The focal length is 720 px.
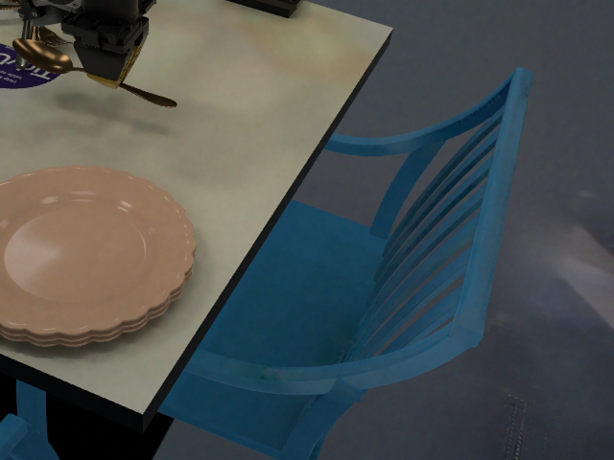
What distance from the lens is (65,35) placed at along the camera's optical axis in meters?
0.99

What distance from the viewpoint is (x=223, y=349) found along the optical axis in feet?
3.29

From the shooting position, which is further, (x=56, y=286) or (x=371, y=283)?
(x=371, y=283)

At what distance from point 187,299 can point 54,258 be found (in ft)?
0.43

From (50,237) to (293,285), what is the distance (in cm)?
48.1

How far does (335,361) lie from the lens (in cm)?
102.0

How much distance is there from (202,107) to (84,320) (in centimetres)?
38.9

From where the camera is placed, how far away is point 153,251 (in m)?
0.70

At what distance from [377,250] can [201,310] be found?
0.57 metres

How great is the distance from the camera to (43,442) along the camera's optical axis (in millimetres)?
801

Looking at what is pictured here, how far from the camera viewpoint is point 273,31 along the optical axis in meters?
1.09

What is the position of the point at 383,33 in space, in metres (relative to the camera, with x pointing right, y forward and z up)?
(0.121, 1.142, 0.312)

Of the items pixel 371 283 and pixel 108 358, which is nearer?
pixel 108 358

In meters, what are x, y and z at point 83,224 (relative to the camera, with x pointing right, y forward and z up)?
(-0.221, 0.715, 0.005)

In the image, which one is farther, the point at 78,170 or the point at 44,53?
the point at 44,53

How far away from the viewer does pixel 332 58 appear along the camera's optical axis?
1058 millimetres

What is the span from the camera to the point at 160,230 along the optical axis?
0.71 metres
